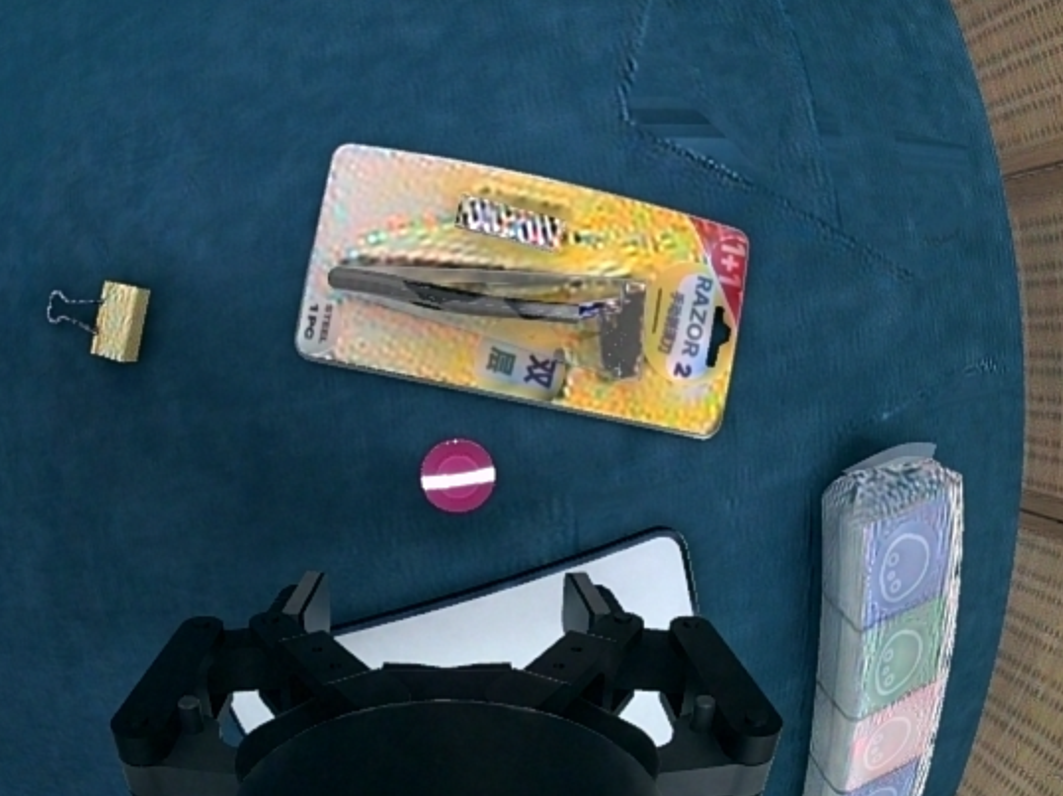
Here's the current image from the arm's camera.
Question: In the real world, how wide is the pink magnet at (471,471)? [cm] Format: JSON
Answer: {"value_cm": 3.0}

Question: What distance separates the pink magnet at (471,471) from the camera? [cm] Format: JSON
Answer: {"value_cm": 24.2}

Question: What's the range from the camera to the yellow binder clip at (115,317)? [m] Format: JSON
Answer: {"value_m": 0.229}

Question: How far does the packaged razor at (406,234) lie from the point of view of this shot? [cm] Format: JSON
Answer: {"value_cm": 23.6}

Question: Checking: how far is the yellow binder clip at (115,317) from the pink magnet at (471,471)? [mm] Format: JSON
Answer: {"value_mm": 164}

